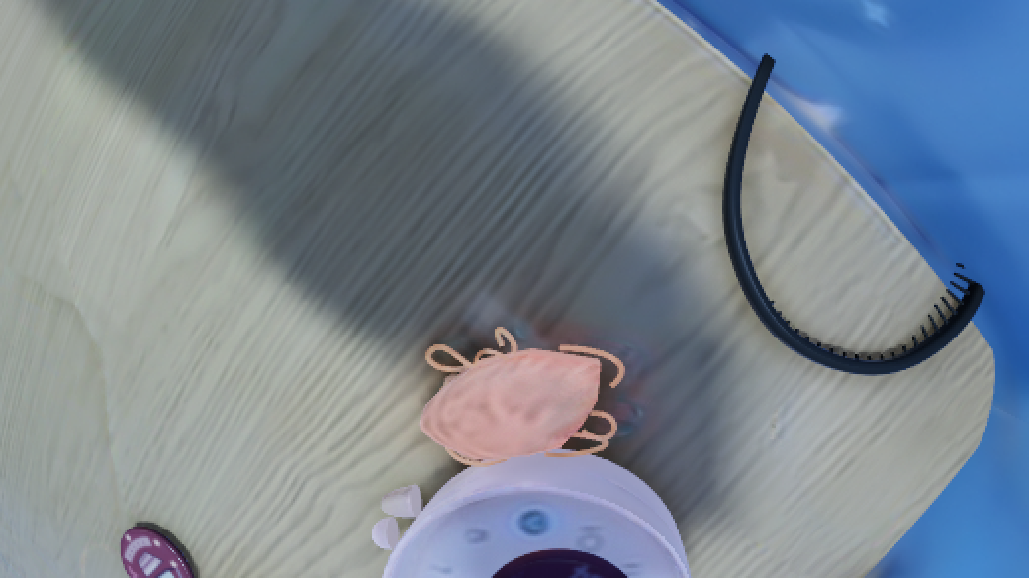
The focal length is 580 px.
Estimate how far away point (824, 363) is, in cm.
20.8
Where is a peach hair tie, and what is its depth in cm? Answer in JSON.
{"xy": [483, 390], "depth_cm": 19.4}
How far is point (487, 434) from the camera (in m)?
0.19
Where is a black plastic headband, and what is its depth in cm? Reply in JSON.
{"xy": [776, 329], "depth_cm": 20.5}
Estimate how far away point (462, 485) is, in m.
0.20
